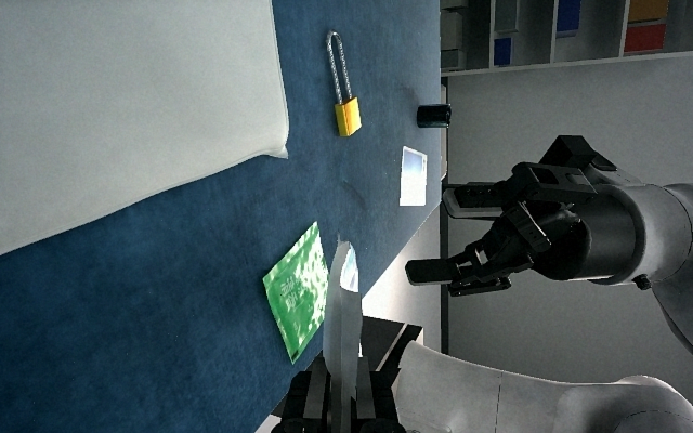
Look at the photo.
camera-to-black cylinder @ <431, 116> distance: 652 mm
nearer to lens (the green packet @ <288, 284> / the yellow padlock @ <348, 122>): the green packet
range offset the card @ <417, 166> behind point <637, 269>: 370 mm
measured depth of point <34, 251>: 171 mm
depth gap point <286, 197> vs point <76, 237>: 153 mm
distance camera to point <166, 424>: 241 mm
